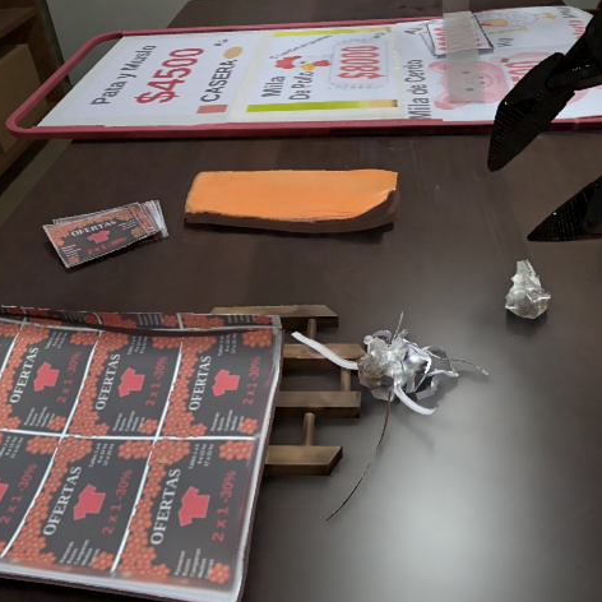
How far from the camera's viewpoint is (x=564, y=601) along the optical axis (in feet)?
1.186

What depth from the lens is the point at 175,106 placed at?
885 millimetres

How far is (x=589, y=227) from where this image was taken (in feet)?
1.293

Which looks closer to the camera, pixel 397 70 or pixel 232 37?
pixel 397 70

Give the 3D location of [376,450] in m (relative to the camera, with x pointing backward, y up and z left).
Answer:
(-0.440, -0.104, -0.052)

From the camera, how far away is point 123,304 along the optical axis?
1.884ft

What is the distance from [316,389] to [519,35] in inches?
30.18

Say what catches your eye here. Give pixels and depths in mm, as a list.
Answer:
- wooden slatted stand (305, 453): 424 mm
- folded orange cloth (365, 200): 647 mm
- framed price sign board (190, 96): 910 mm
- uncut flyer sheet (14, 435): 457 mm

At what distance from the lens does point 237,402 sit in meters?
0.448

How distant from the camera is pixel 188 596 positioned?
356 mm

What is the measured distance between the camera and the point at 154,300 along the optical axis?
576 mm

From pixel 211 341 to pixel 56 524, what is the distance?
0.168 metres

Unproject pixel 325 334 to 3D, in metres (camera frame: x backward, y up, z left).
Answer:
(-0.529, -0.028, -0.021)

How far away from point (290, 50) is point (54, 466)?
32.13 inches

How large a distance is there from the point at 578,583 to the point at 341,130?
588 millimetres

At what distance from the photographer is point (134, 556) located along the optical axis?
38.2 centimetres

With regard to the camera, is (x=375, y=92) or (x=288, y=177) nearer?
(x=288, y=177)

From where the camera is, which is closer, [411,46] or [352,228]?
[352,228]
